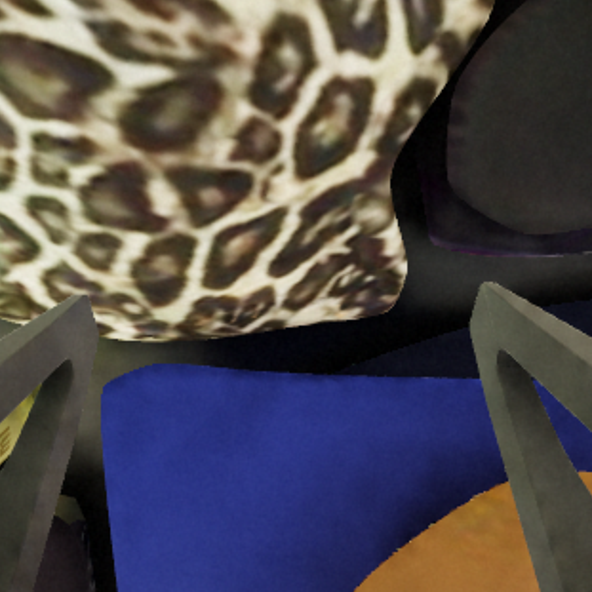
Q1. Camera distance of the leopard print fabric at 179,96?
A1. Looking through the camera, the leopard print fabric at 179,96 is about 128 mm away.

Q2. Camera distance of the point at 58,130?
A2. Looking through the camera, the point at 58,130 is about 139 mm away.

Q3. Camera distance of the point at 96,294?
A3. Looking through the camera, the point at 96,294 is about 182 mm away.

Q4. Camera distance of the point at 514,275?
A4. Looking through the camera, the point at 514,275 is about 217 mm away.

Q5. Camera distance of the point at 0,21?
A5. Looking through the camera, the point at 0,21 is about 129 mm away.

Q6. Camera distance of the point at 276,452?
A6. Looking through the camera, the point at 276,452 is about 169 mm away.

